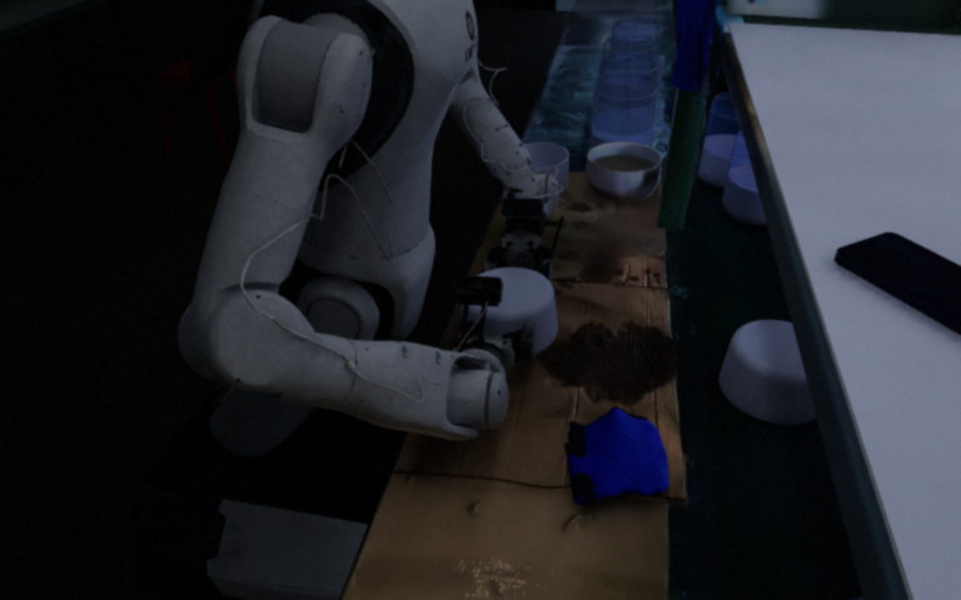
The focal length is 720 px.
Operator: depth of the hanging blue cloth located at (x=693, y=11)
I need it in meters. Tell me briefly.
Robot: Around 1.061 m.
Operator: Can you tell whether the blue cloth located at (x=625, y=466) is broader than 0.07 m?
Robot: Yep.
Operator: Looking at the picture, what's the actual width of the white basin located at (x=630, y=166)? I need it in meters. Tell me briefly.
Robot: Looks like 0.164 m.
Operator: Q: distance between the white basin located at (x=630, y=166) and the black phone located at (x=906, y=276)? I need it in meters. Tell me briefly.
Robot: It comes to 1.123 m.
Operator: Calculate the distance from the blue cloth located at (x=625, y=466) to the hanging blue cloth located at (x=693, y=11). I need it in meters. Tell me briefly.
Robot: The distance is about 0.662 m.
